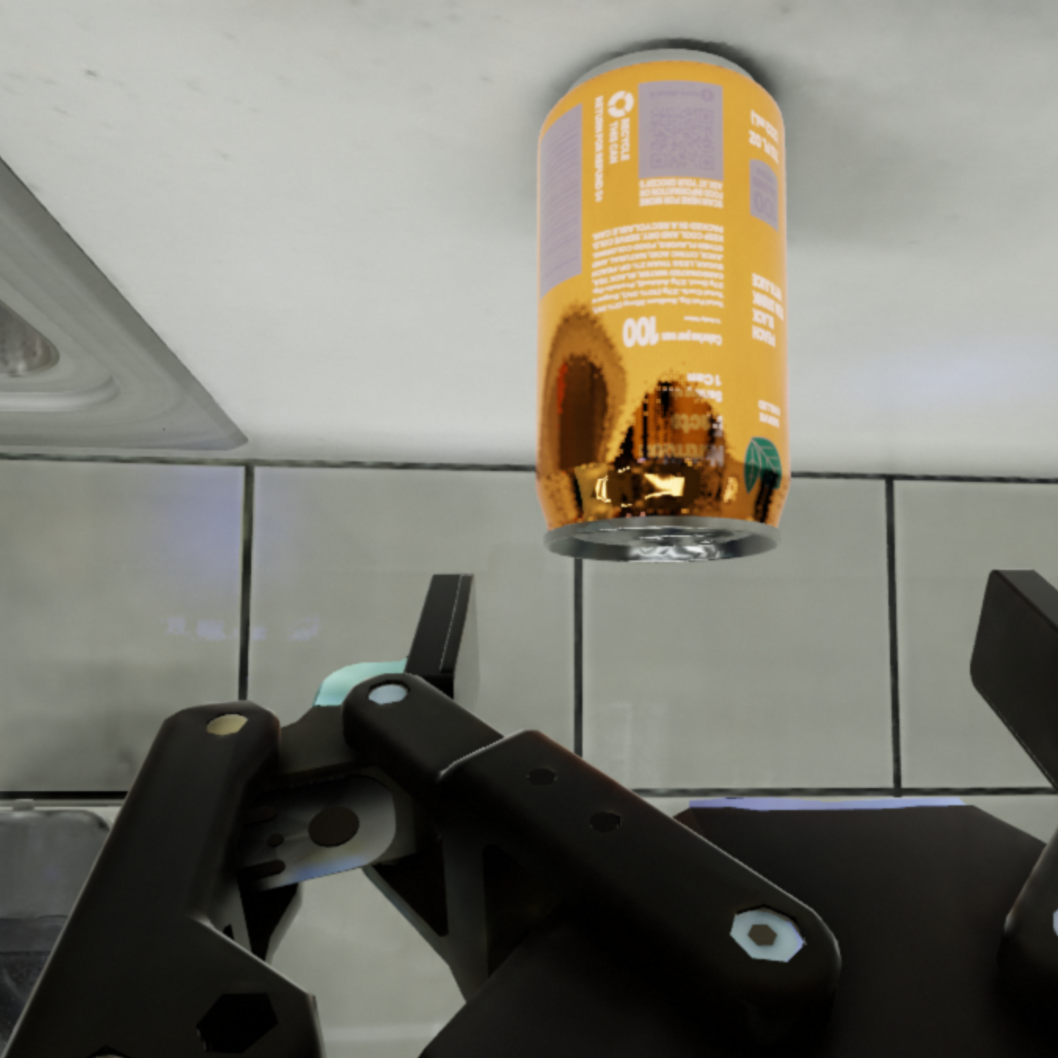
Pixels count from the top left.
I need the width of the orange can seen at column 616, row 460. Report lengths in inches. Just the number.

2.2

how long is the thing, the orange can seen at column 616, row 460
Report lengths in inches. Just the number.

4.3

